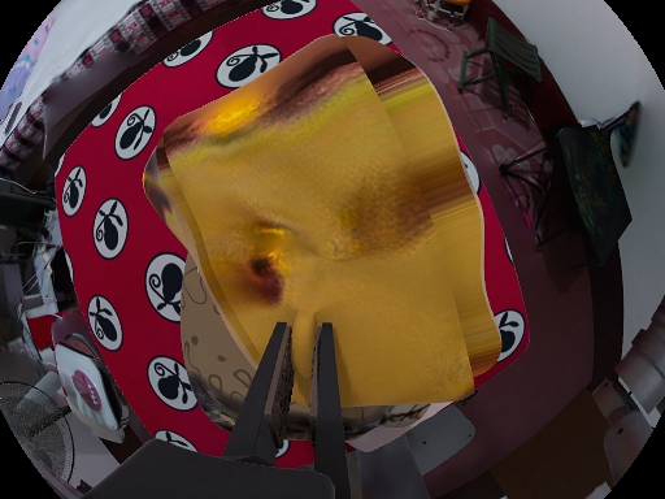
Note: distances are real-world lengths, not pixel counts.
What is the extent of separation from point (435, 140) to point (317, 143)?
6.0 centimetres

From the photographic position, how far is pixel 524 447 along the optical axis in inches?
34.71

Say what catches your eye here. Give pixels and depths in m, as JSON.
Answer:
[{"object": "folded yellow garment", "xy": [398, 244], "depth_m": 0.096}, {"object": "yellow stool", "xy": [463, 17], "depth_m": 0.832}, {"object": "dark green folding stool", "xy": [516, 43], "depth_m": 0.596}]

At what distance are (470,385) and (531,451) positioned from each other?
5.658 feet

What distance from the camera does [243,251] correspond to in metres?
0.11

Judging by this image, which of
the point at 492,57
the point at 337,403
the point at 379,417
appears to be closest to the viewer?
the point at 337,403

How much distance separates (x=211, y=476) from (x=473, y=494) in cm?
179.6

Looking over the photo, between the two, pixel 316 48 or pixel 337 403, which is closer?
pixel 337 403

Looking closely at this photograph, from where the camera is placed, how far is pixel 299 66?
0.300 feet

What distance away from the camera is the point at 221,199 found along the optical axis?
0.11 meters

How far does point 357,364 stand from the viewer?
0.12 meters

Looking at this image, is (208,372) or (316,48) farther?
(208,372)

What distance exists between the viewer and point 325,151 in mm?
91

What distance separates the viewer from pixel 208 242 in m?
0.12

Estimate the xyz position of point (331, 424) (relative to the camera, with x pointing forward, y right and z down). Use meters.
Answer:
(0.056, 0.000, 0.046)

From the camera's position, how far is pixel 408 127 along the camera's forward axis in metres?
0.11

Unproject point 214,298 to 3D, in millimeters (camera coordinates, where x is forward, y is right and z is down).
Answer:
(132, -67, 28)

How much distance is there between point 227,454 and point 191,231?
117 mm
